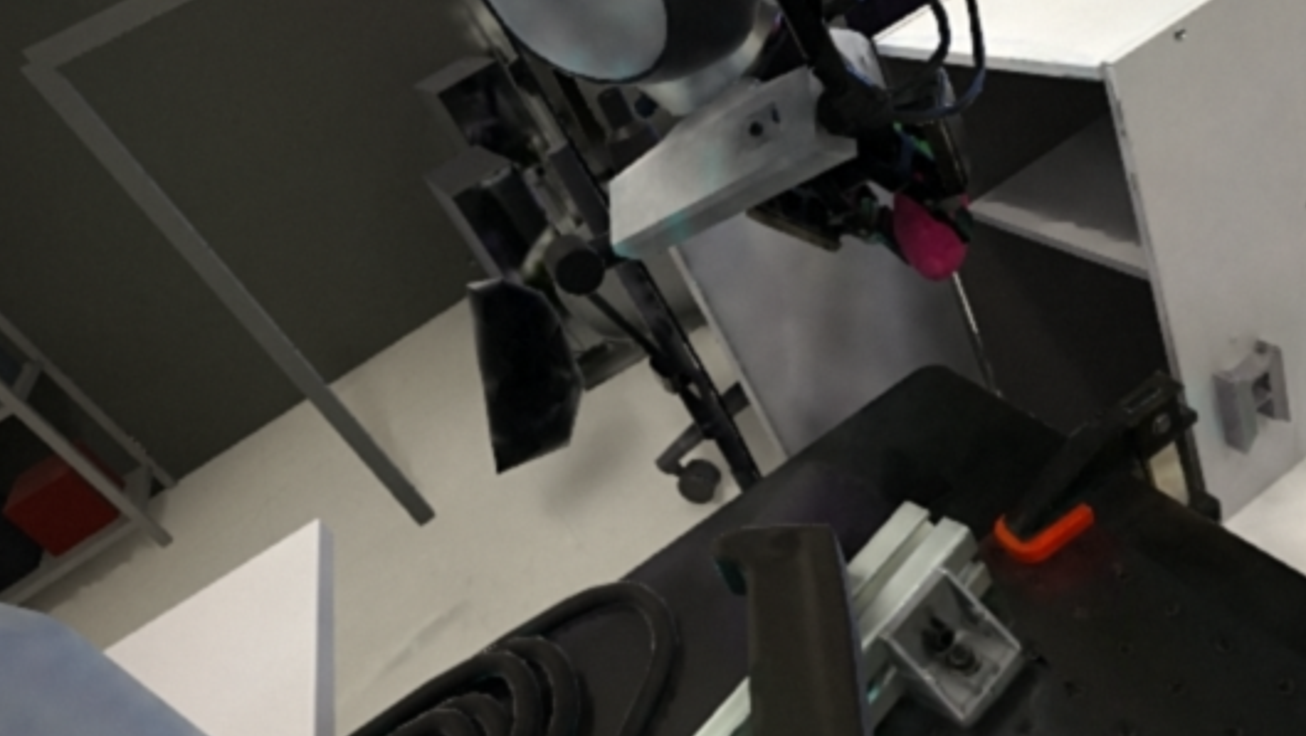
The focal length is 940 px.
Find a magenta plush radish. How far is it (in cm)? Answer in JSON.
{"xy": [914, 240], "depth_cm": 54.2}
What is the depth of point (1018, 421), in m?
0.514
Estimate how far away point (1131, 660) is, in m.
0.363
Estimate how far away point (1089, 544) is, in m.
0.414
